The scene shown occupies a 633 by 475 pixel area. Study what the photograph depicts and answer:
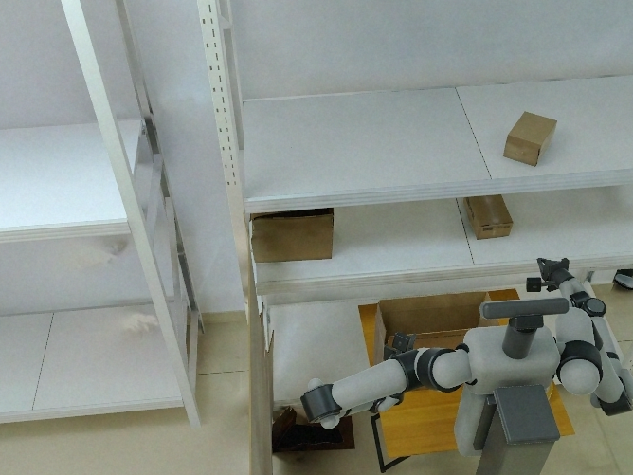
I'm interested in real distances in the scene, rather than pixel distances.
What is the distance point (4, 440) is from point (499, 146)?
2225mm

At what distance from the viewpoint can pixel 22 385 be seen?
2.718 meters

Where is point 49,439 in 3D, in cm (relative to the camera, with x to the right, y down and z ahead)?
(-106.8, 80.8, 281.3)

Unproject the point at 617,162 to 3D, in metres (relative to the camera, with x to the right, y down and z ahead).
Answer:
(0.883, -0.220, 2.036)

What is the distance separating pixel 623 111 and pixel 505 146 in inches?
18.73

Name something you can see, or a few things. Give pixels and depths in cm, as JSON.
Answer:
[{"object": "brown box", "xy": [532, 133], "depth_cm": 200.6}, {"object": "small sealed brown carton", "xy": [493, 216], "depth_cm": 228.4}]

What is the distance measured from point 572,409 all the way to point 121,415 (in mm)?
1849

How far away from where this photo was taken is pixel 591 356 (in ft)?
4.911

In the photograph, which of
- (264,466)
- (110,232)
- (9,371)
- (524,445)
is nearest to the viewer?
(524,445)

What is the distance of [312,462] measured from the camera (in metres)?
2.716

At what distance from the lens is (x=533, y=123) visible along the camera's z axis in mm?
2037

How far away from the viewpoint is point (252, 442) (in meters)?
1.520

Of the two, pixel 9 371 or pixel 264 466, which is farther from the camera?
pixel 9 371

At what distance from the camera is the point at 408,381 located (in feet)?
5.251

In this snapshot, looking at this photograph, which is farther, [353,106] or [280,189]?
[353,106]

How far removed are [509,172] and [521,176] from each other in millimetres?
38

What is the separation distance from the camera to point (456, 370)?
4.955ft

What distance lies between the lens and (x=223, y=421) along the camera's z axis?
2848mm
